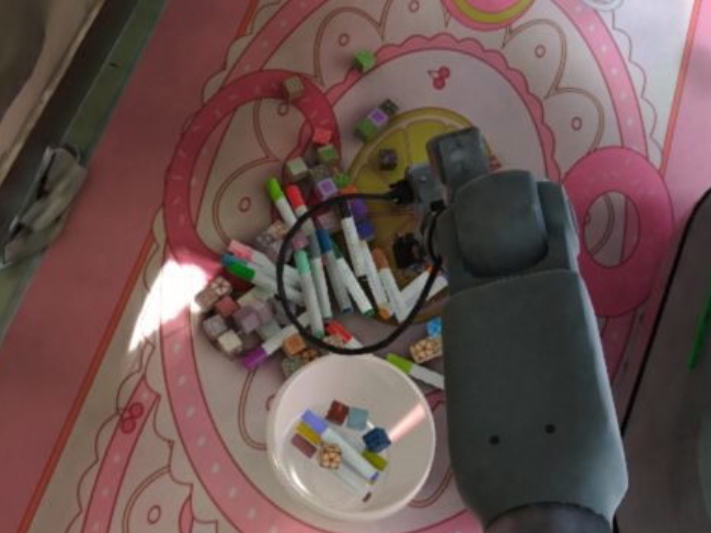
Camera-to-white bucket near column 326, row 379 range?

1023 mm or so.

So how far away from us is the crumpled grey-green scrap near column 71, row 175 in this picture?

Roughly 1112 mm.

The point at column 411, row 255 further away than the blue-capped marker near column 346, row 301? True or false?

False

